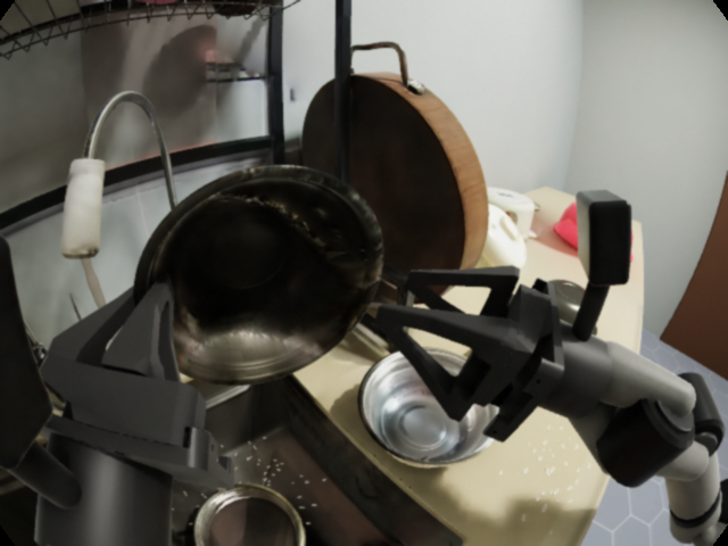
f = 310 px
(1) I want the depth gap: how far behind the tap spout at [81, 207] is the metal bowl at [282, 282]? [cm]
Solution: 12.0 centimeters
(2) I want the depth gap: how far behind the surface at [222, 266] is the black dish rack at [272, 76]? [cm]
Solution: 17.9 centimeters
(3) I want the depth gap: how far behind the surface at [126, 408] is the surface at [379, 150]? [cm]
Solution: 24.9 centimeters
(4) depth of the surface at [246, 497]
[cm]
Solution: 33.9 centimeters
